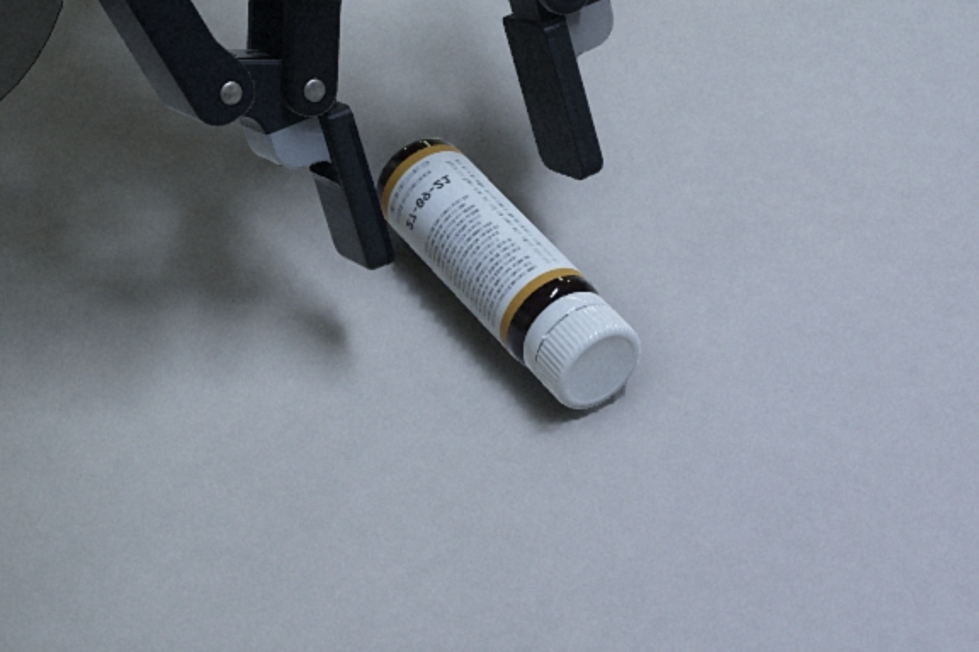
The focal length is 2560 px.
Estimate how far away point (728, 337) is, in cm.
58.8
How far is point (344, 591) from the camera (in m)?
0.54
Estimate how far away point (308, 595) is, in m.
0.54
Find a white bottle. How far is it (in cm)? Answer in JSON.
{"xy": [464, 240], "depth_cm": 58.3}
